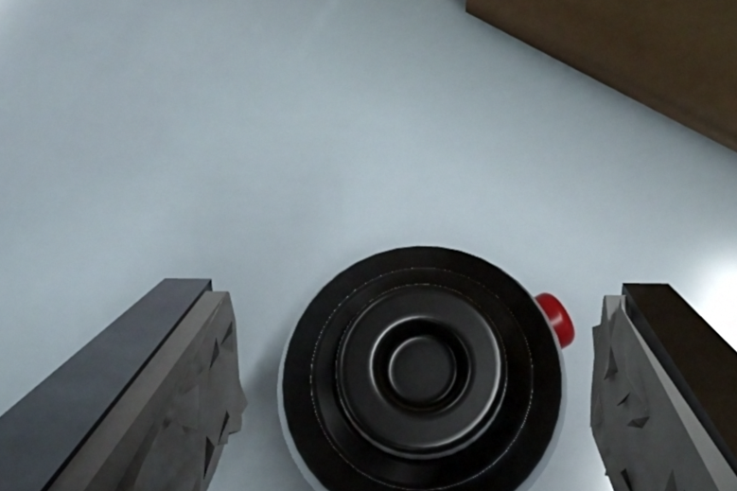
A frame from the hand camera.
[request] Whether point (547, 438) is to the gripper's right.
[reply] Yes
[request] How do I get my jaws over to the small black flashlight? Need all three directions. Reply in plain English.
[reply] 0.2 cm to the right, 0.6 cm down and 1.2 cm forward to get there.
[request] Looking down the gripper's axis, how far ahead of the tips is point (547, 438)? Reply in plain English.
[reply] I'd say 1.5 cm.
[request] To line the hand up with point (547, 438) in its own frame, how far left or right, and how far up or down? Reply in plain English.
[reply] To line the gripper up with point (547, 438) in its own frame, it should move 1.6 cm to the right and 1.9 cm down.
